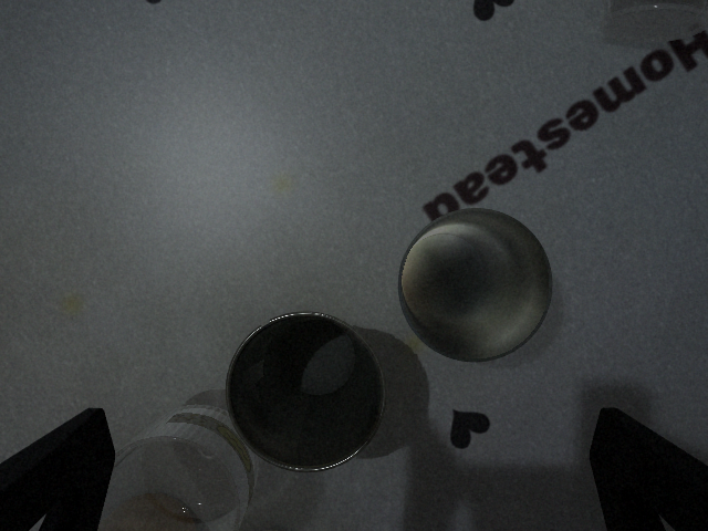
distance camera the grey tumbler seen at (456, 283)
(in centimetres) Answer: approximately 40.0 centimetres
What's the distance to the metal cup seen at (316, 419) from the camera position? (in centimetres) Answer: approximately 36.1 centimetres
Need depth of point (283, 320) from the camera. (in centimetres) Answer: approximately 30.3 centimetres
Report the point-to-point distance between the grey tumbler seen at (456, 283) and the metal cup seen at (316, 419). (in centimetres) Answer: approximately 12.5 centimetres
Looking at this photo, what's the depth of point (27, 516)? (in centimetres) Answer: approximately 9.5 centimetres
